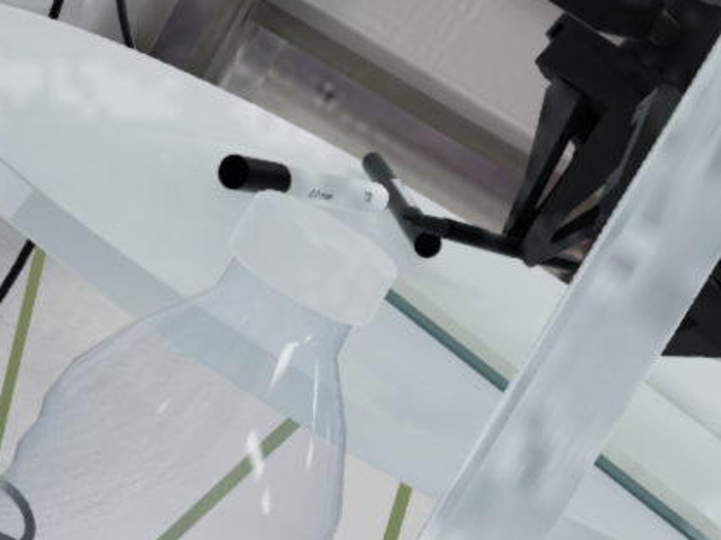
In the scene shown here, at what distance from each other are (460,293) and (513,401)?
17.91 inches

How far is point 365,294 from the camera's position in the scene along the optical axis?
580 mm

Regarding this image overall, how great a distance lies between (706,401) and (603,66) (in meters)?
0.16

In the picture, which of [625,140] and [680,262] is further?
[625,140]

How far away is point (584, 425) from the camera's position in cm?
95.5

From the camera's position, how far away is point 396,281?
1.37 metres

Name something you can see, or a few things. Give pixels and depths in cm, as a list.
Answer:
- white marker (379, 198): 149.8 cm

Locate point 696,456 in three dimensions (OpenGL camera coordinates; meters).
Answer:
(0.143, -0.080, -1.360)

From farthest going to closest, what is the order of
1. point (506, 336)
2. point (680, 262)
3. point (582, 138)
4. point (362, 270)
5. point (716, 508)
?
point (582, 138)
point (506, 336)
point (716, 508)
point (680, 262)
point (362, 270)

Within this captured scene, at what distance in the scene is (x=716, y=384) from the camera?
5.002 feet

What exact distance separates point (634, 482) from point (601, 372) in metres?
0.33

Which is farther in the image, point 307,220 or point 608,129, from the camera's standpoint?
point 608,129

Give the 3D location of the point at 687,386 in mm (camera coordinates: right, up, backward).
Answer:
(151, -54, -1472)

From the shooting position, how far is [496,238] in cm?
145.3

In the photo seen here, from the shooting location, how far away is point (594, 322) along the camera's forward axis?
0.95 m

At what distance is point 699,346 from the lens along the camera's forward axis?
118.6cm

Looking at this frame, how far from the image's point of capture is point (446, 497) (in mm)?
965

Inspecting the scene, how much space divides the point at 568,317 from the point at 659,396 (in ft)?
1.64
